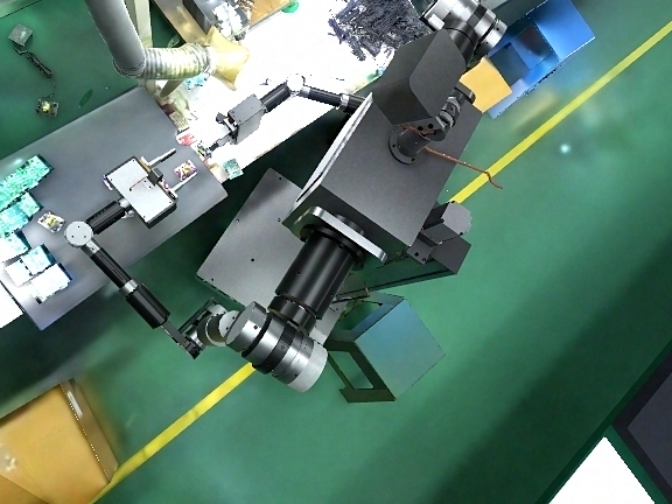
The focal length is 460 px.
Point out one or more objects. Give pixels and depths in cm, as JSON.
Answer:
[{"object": "beige fume duct", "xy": [161, 61], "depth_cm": 102.2}]

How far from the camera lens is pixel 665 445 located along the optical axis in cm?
159.7

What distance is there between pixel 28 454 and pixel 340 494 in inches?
49.33

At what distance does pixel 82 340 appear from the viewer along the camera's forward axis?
5.822 feet

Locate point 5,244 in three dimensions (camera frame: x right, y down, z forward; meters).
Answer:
(-0.785, -0.018, 1.021)

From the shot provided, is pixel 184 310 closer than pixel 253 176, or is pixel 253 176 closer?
pixel 184 310

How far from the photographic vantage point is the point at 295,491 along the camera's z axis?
196.0cm

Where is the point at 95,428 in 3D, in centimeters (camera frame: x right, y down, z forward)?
(-92.2, 67.7, 167.9)

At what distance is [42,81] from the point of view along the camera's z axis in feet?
3.91

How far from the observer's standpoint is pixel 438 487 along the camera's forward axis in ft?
7.14

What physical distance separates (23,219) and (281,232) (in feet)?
2.89

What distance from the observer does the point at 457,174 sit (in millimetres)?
2504

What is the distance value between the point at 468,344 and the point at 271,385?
1.01 meters

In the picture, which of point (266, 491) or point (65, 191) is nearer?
point (65, 191)

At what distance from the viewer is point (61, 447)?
1.45m

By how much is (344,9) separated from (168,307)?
1.33m

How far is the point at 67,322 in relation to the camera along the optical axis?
69.53 inches

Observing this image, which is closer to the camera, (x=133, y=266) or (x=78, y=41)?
(x=78, y=41)
